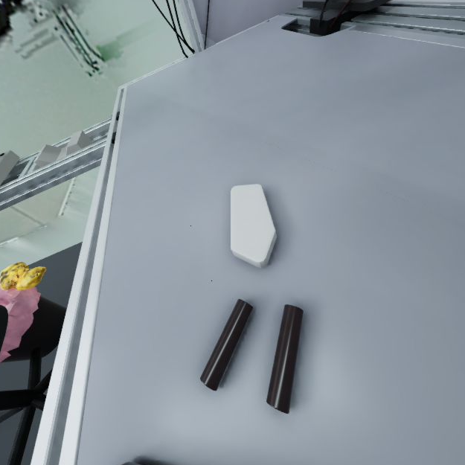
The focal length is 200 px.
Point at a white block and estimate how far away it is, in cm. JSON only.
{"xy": [248, 202], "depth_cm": 15.7}
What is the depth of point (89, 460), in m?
0.101
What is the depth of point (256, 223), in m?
0.144
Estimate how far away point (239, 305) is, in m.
0.114
